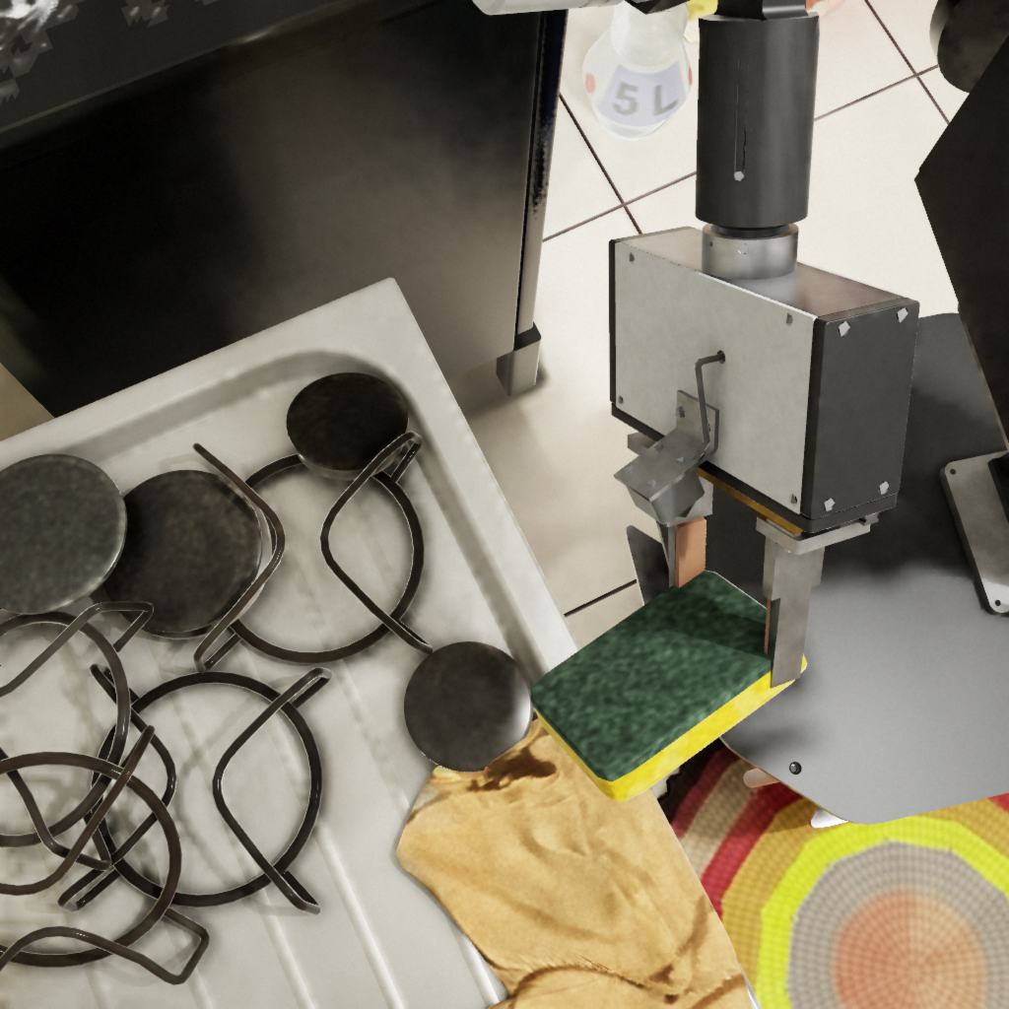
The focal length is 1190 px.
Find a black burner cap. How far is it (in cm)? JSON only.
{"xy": [362, 413], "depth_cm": 74.8}
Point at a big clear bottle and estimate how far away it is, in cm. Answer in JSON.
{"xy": [648, 73], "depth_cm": 160.3}
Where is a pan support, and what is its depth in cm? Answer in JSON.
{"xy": [288, 890], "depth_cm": 65.3}
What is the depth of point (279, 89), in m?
0.828
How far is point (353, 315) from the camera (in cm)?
78.1
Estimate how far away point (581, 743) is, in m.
0.512
